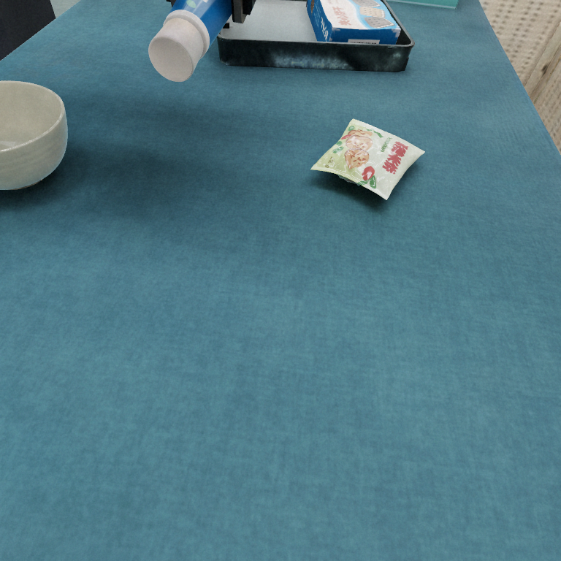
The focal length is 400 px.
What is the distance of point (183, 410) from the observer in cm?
25.5

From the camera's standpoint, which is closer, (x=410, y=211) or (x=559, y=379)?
(x=559, y=379)

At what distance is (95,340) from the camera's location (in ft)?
0.920

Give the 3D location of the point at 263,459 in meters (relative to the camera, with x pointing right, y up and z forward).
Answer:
(-0.010, -0.109, 0.241)

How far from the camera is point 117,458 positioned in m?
0.235

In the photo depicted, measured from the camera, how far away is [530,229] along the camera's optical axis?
391 millimetres

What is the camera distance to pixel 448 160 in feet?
1.489

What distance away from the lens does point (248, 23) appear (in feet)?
2.114

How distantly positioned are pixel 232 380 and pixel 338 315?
0.096 m

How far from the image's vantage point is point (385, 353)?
0.293m

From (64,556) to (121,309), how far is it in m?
0.153

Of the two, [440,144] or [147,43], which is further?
[147,43]

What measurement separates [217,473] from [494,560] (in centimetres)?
16.1

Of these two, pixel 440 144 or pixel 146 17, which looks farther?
pixel 146 17

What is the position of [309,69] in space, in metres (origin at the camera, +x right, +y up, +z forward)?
(0.041, 0.301, 0.567)

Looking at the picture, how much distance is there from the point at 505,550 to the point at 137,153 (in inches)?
17.36

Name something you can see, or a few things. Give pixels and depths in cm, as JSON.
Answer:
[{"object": "snack bag", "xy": [375, 169], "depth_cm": 38.2}]

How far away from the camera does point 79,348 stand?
0.905ft
